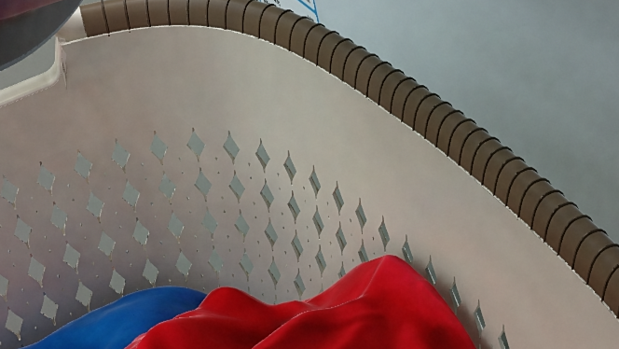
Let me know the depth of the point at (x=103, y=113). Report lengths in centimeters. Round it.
47 cm
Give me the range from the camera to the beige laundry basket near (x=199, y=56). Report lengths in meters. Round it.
0.45 m
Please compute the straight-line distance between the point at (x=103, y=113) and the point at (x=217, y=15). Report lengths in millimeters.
55 mm
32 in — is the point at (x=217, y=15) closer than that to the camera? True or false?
True
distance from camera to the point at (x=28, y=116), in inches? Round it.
18 in
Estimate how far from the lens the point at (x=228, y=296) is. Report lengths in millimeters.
418 mm
